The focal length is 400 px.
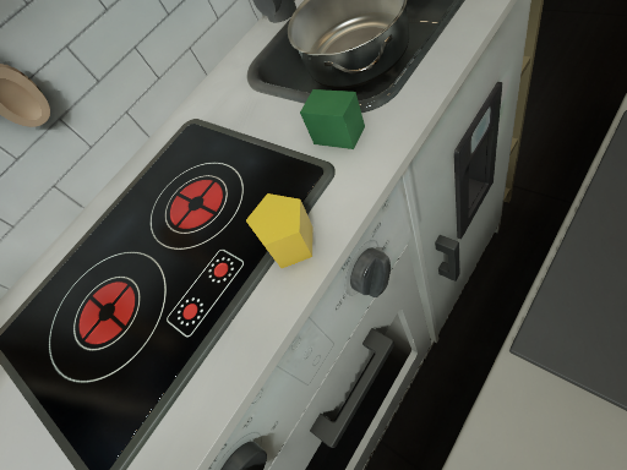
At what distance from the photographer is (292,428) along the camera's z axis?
13.91 inches

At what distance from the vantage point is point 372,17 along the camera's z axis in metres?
0.447

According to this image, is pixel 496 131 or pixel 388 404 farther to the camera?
pixel 388 404

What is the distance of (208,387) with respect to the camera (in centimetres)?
26.3

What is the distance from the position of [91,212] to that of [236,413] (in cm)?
26.2

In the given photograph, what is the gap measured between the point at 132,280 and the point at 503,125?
0.493 metres

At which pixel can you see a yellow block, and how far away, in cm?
(294, 225), 25.8 cm

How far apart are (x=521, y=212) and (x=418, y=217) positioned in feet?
1.822

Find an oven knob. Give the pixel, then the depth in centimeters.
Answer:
(372, 261), 32.3 centimeters

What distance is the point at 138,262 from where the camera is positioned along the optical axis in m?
0.334

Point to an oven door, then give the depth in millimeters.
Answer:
[398, 343], 575 millimeters

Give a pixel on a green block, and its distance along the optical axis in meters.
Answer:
(341, 111), 0.302 meters

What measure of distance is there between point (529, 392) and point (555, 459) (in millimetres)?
46

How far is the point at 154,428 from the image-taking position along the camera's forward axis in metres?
0.259

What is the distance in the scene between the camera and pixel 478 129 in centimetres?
43.2

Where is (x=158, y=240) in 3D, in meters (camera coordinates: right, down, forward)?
(-0.132, 0.005, 0.340)

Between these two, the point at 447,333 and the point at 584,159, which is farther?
the point at 584,159

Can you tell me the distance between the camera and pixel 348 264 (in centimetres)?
32.0

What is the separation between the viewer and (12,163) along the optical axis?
13.44 inches

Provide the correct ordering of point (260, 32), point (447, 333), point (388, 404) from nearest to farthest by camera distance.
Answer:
point (260, 32) → point (388, 404) → point (447, 333)

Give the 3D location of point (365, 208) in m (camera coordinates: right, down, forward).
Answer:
(0.039, -0.019, 0.296)
